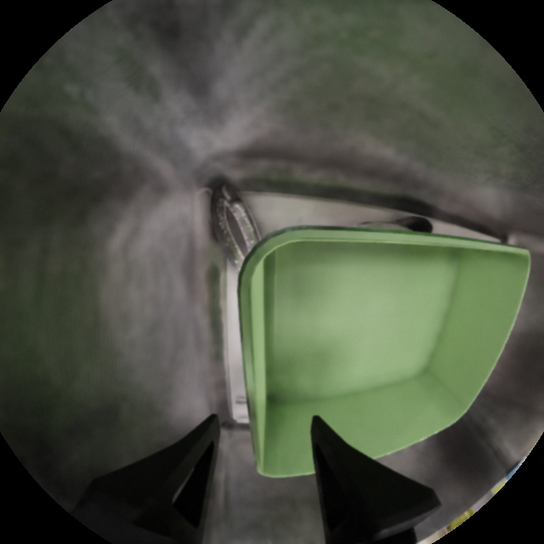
distance camera to the green plastic tub at (442,308) - 224 millimeters
distance camera to the spot at pixel (399,196) - 207 millimeters
distance camera to the spot at pixel (340,59) - 39 millimeters
distance camera to the spot at pixel (254,507) - 167 millimeters
distance camera to the spot at pixel (106,226) - 66 millimeters
distance camera to the spot at pixel (269,87) - 60 millimeters
